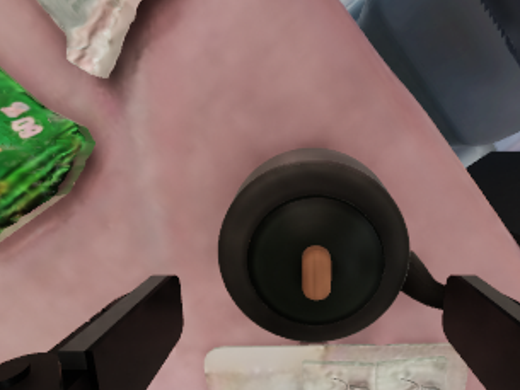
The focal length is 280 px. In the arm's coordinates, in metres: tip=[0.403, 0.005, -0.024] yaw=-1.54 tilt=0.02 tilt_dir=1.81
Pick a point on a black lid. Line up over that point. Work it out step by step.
Black lid: at (290, 246)
Where the gripper would land: (311, 279)
Error right in the image ~ -0.009 m
Error up in the image ~ 0.010 m
Image right, in the arm's axes = (cos(yaw), sin(yaw)) = (cos(-1.54), sin(-1.54)) = (0.031, -1.000)
Image up, in the arm's axes = (-sin(yaw), cos(yaw)) = (1.000, 0.031)
Move = error right * image right + error up * image up = -0.009 * (0.031, -1.000) + 0.010 * (1.000, 0.031) = (0.010, 0.009) m
Goal = tip + move = (0.403, 0.005) + (0.010, 0.009) = (0.413, 0.014) m
Length of the move = sqrt(0.010**2 + 0.009**2) = 0.013 m
Already lined up (within 0.02 m)? 0.013 < 0.02, so yes
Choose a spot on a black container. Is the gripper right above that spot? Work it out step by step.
Black container: at (413, 276)
Where the gripper would land: (311, 279)
Error right in the image ~ 0.050 m
Error up in the image ~ -0.011 m
Image right, in the arm's axes = (cos(yaw), sin(yaw)) = (cos(-1.54), sin(-1.54)) = (0.031, -1.000)
Image up, in the arm's axes = (-sin(yaw), cos(yaw)) = (1.000, 0.031)
Move = error right * image right + error up * image up = 0.050 * (0.031, -1.000) + (-0.011) * (1.000, 0.031) = (-0.009, -0.050) m
Goal = tip + move = (0.403, 0.005) + (-0.009, -0.050) = (0.394, -0.045) m
Length of the move = sqrt((-0.009)**2 + (-0.050)**2) = 0.051 m
Lined up (within 0.02 m)? 0.051 >= 0.02, so no
